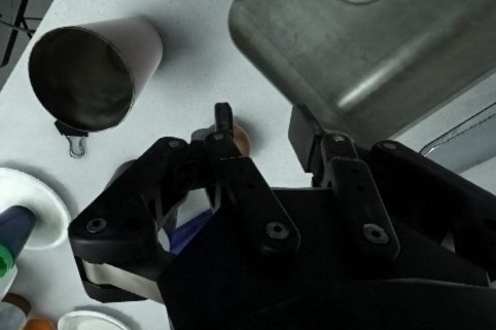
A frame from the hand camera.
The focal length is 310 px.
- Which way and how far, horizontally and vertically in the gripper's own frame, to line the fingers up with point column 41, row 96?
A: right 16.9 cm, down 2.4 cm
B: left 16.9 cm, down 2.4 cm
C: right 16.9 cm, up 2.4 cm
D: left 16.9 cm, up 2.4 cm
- B
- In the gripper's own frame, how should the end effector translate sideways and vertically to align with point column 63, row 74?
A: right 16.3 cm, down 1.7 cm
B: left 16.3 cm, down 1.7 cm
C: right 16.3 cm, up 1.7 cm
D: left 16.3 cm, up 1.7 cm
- B
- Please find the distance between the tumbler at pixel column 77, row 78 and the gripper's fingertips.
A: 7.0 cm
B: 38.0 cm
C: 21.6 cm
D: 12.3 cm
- C
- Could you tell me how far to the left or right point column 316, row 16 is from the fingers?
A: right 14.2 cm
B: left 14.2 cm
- A
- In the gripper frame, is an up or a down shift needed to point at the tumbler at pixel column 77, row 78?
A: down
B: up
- A
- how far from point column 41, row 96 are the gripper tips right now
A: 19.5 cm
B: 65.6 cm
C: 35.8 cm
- A
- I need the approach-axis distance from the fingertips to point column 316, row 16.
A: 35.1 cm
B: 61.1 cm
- A
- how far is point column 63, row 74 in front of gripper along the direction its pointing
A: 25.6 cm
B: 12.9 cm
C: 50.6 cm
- B
